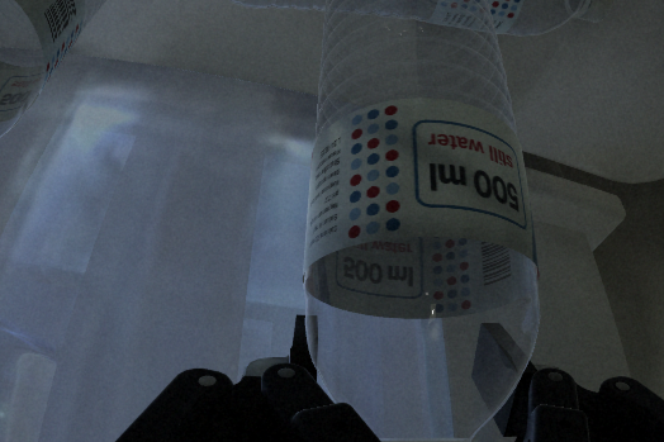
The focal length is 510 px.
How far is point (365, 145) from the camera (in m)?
0.121
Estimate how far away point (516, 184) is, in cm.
12.0
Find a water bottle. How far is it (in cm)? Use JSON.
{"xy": [425, 136], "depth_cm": 11.7}
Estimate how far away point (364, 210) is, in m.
0.114
